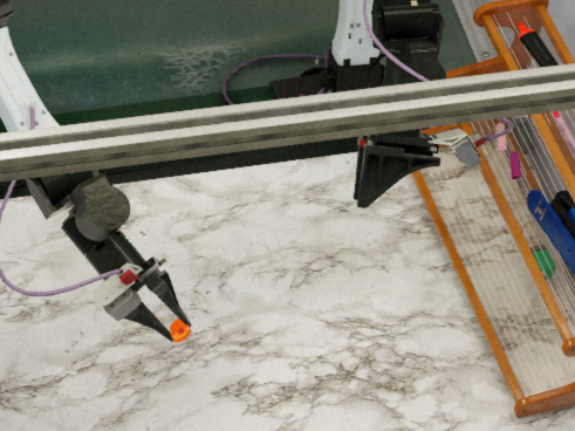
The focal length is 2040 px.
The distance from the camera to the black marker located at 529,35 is 286 centimeters.
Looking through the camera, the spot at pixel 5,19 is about 260 centimeters away.
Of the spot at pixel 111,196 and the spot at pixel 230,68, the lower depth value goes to the spot at pixel 111,196.
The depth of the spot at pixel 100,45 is 318 centimeters.
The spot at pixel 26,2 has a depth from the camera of 321 centimeters.
